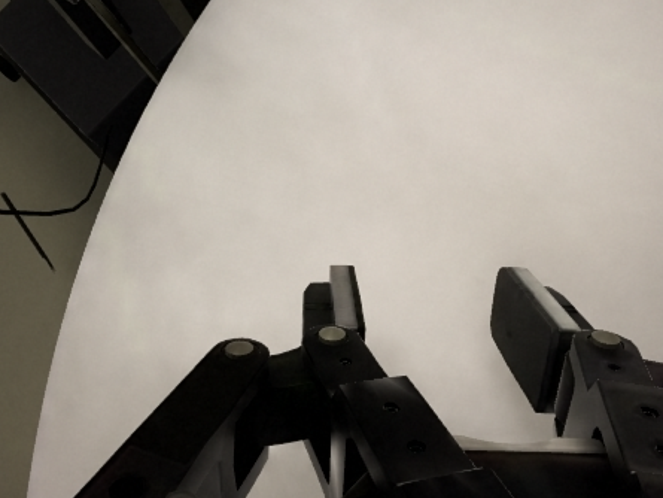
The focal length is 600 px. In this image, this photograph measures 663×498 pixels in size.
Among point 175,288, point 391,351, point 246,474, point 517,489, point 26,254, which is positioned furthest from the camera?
point 26,254

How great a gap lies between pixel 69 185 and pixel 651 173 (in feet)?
3.83

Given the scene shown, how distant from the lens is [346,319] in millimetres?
131

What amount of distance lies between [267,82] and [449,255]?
0.393 feet

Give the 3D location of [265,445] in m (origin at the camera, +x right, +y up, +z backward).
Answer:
(-0.013, -0.039, -0.116)

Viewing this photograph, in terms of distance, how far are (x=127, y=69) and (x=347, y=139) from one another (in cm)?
83.4

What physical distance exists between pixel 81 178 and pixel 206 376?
120.4 cm

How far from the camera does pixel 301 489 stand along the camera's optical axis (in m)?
0.23

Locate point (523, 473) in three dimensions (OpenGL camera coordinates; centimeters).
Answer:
(2.8, -3.3, -9.0)

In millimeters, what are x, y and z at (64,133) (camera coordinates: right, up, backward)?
(-566, 245, -1234)

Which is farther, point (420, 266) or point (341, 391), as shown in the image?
point (420, 266)

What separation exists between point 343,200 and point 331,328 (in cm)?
14.3

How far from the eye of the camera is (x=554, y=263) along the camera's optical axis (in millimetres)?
234

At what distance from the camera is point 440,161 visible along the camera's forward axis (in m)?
0.25

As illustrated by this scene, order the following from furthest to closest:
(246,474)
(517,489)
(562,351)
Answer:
(562,351), (246,474), (517,489)

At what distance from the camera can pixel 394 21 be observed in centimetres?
27.9

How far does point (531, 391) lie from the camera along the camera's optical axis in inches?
5.54

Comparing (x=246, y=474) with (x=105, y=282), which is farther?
(x=105, y=282)

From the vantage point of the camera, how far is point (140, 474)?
0.08 metres

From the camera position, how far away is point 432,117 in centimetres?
26.1

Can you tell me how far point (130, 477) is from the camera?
8.2cm

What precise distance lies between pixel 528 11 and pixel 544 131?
2.30 inches

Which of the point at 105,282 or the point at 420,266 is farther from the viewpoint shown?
the point at 105,282
